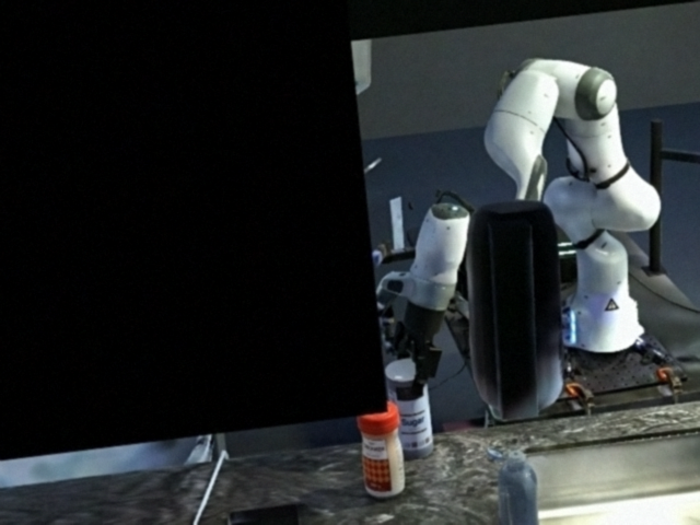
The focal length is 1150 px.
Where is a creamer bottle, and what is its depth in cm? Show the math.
Location: (381, 474)
Endpoints: (363, 465), (403, 462)
Apparent size = sqrt((403 - 363)**2 + (465 - 462)**2) = 40 px
Actual size ~ 7.3 cm
Distance from the camera = focal length * actual size / apparent size = 1150 * 7.3 / 40 = 209.9 cm
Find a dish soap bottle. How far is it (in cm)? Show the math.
Location: (520, 490)
Endpoints: (498, 493), (537, 493)
Apparent size = 537 - 498 = 39 px
Actual size ~ 5.8 cm
Distance from the camera = focal length * actual size / apparent size = 1150 * 5.8 / 39 = 171.0 cm
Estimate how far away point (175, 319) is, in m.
1.427
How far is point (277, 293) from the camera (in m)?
1.423
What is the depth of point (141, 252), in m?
1.388
